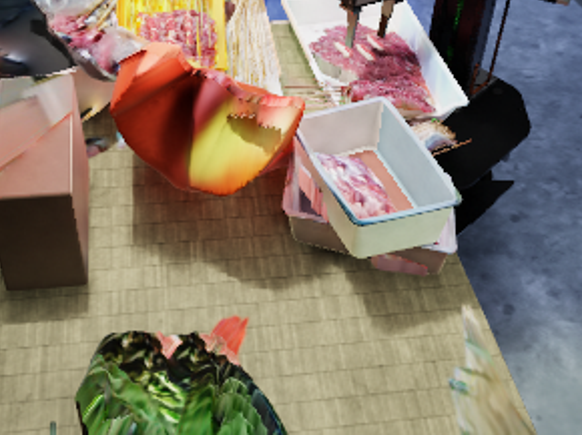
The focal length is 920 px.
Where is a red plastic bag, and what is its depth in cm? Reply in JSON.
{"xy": [227, 129], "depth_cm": 138.2}
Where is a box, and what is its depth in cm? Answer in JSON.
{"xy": [37, 183], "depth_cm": 130.1}
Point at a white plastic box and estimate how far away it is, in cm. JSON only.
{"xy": [416, 221], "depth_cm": 137.1}
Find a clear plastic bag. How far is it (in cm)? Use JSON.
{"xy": [95, 35], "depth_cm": 165.5}
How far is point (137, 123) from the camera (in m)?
1.42
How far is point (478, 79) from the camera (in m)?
2.52
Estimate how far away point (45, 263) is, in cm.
138.6
